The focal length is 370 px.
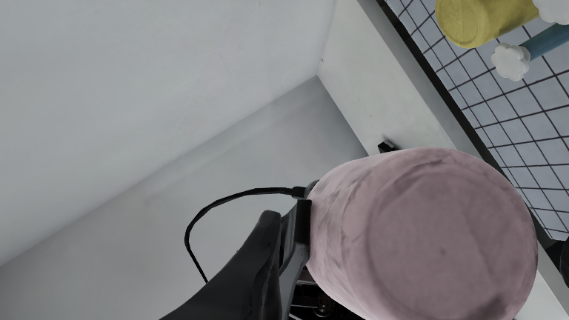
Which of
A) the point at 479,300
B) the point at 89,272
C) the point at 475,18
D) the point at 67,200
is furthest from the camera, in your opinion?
the point at 89,272

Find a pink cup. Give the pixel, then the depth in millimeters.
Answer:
(408, 220), 105 millimeters

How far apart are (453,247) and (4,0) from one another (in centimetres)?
45.9

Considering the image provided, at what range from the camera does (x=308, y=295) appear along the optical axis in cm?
21.4

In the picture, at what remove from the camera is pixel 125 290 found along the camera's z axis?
4.094 feet

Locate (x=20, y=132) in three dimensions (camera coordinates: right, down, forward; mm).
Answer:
(-427, -44, 597)

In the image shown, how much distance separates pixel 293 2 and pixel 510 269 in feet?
2.317

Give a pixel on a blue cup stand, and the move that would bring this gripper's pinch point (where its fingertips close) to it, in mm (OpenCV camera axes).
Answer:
(552, 37), offset (159, -119, 164)

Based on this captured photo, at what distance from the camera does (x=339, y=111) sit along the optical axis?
1306 mm

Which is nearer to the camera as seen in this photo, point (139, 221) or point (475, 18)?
point (475, 18)

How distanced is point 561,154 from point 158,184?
3.724 feet

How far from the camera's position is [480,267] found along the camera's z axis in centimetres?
10.3

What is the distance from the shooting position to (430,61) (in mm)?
642

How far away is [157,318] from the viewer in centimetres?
123.9

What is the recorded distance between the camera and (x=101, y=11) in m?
0.456

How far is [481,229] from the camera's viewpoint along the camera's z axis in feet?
0.345

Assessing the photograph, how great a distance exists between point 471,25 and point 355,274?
0.900 feet

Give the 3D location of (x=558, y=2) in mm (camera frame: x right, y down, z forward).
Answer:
(166, -95, 223)

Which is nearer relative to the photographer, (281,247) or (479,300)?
(479,300)
